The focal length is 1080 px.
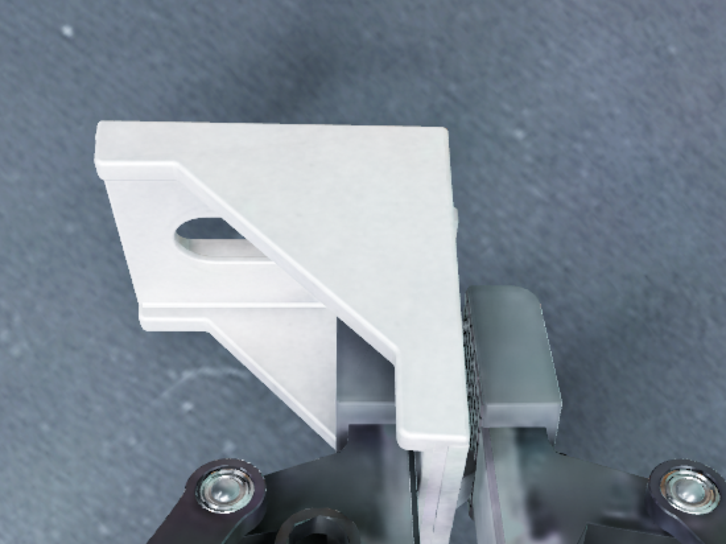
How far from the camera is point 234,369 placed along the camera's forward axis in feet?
0.60

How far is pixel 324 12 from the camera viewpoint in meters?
0.19

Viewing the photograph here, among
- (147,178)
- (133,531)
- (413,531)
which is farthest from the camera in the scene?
(133,531)

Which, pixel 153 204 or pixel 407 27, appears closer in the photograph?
pixel 153 204

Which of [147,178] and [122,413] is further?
[122,413]

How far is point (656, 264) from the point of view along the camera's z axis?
0.18 meters

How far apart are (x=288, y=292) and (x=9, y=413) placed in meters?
0.07

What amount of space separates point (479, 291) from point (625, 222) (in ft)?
0.24

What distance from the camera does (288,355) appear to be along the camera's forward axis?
0.14 m

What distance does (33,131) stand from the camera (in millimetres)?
184

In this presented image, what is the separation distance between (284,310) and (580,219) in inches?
2.56

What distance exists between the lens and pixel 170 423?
7.17 inches

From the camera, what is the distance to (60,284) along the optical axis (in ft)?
0.60

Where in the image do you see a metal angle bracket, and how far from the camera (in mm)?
(301, 202), 114 mm

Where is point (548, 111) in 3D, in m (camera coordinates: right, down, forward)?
(0.032, -0.028, 0.186)

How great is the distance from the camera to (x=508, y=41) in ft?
0.61

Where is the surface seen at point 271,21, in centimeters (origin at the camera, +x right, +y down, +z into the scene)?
(-1.6, -4.3, 18.6)
